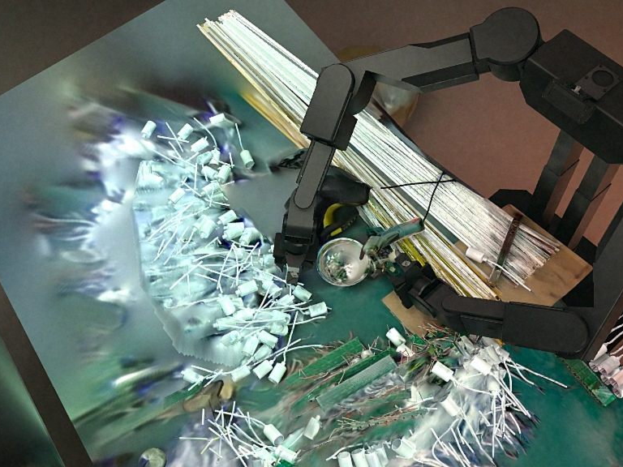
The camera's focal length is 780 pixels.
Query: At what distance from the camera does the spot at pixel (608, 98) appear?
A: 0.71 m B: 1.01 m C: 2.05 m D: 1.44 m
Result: D
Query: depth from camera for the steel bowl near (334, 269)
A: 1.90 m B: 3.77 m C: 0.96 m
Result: A
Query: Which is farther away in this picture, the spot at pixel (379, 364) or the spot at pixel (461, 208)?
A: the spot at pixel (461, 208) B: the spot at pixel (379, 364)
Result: A
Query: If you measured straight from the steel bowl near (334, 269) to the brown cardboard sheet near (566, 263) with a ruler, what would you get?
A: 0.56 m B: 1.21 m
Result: A
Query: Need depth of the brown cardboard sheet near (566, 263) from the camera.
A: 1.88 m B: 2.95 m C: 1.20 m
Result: A
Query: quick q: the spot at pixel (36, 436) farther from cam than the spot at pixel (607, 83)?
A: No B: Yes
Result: B
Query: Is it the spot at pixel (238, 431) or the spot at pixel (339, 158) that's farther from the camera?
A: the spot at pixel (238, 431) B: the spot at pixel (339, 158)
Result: B
